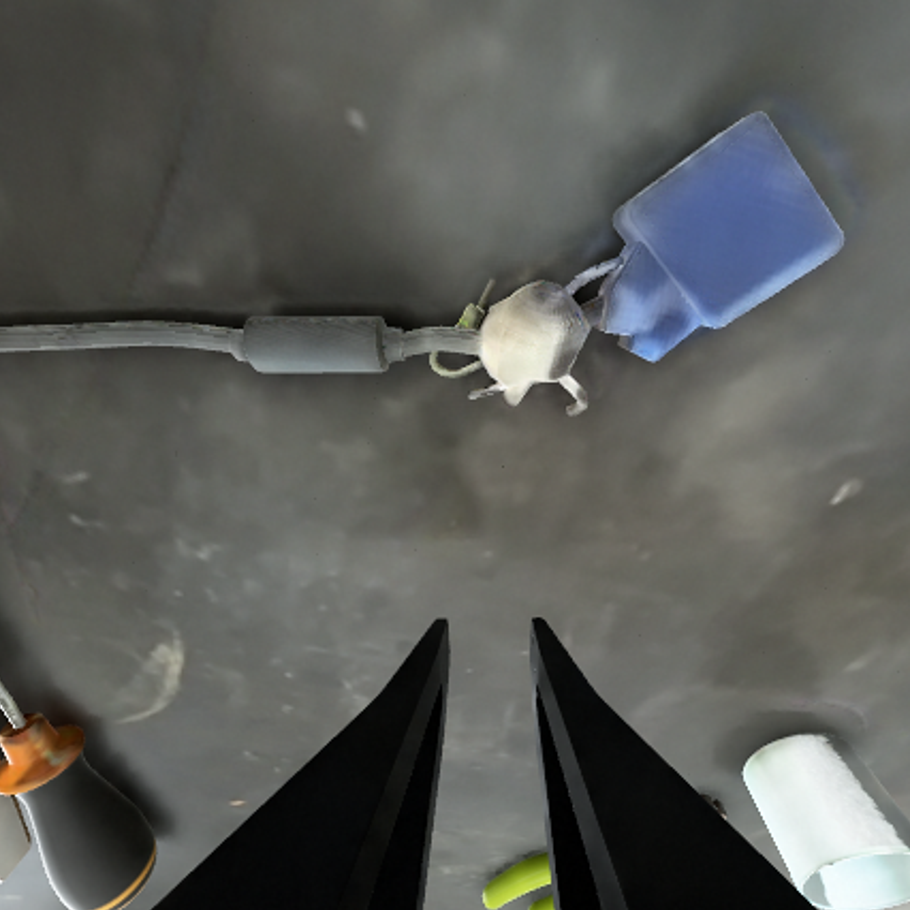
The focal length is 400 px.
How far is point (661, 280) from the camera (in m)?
0.087
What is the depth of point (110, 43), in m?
0.078
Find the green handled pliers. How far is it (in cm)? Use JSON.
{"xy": [532, 868], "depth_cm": 22.1}
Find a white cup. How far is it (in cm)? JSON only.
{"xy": [810, 793], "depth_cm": 16.3}
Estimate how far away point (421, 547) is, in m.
0.133
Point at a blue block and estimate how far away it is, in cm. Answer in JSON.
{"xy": [735, 250], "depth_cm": 8.1}
